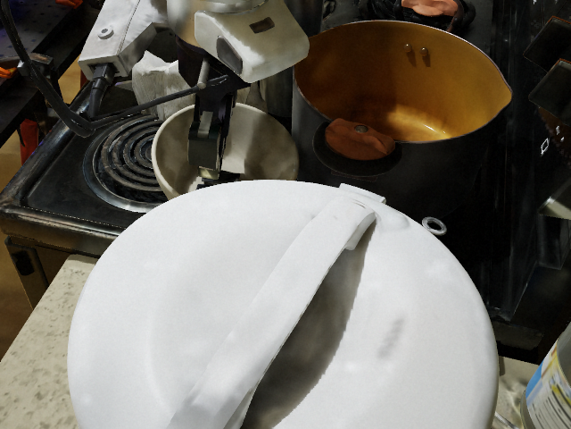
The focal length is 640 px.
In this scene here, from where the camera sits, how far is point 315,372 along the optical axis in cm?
37.2

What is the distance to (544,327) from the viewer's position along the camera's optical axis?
24.39 inches

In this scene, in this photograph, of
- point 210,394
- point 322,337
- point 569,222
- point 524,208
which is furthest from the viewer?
point 524,208

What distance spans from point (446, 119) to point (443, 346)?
48.4cm

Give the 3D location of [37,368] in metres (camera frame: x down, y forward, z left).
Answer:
(0.152, 0.632, 0.244)

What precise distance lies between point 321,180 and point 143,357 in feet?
1.185

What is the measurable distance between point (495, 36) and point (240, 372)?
852mm

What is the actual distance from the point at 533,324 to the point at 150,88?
20.38 inches

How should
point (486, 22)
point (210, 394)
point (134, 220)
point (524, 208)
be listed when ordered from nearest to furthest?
point (210, 394)
point (524, 208)
point (134, 220)
point (486, 22)

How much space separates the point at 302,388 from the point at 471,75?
0.500 metres

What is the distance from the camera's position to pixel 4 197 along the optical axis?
723 millimetres

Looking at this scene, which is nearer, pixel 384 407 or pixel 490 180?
pixel 384 407

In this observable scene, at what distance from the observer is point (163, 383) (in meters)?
0.350

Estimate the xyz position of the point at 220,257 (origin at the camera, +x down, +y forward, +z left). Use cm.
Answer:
(2.8, 41.5, 4.2)

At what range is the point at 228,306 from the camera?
40.2cm

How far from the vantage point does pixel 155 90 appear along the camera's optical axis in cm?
79.3

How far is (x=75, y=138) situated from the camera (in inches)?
32.06

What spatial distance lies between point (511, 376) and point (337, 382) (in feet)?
1.160

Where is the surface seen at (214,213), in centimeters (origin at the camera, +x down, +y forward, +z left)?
(-0.1, 43.9, 4.9)

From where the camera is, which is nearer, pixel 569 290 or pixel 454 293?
pixel 454 293

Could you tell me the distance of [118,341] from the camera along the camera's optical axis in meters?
0.369

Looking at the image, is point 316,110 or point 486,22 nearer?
point 316,110

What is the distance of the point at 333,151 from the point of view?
561 mm
